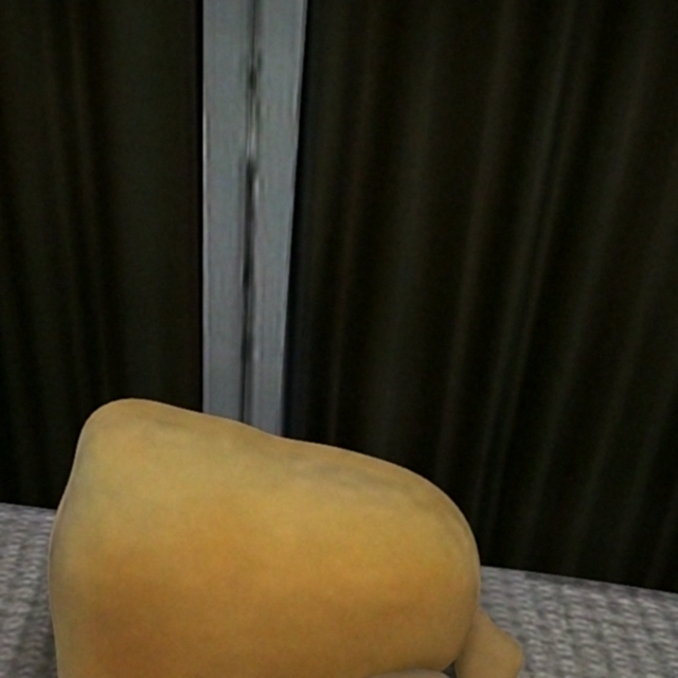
**Question:** Between the surface at <50, 199> and the surface at <458, 667>, which is at greater depth?
a) the surface at <50, 199> b) the surface at <458, 667>
**Answer:** a

**Question:** For this image, determine the depth of the surface at <252, 406>.
a) 12.8 cm b) 6.5 cm c) 49.5 cm d) 25.2 cm
**Answer:** c

**Question:** Please tell me the depth of the surface at <297, 618> as seen from the camera.
a) 22.5 cm b) 45.8 cm c) 32.1 cm
**Answer:** c

